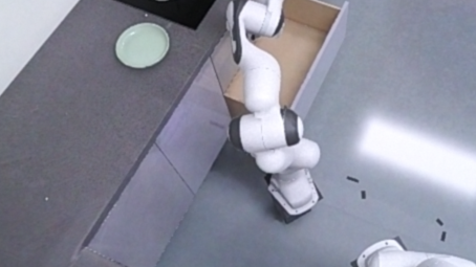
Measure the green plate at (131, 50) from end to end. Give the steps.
Actual size ≈ 19.5 cm
Opposite edges: (116, 45), (168, 45)
Apparent size = 168 - 116 = 52 px
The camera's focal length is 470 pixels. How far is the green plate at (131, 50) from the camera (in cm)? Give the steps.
Depth = focal length × actual size / apparent size = 470 × 19.5 / 52 = 176.2 cm
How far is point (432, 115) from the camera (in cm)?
257.0
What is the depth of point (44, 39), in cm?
182.5
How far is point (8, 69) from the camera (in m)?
1.721
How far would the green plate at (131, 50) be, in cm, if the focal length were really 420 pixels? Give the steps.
Depth = focal length × actual size / apparent size = 420 × 19.5 / 52 = 157.5 cm
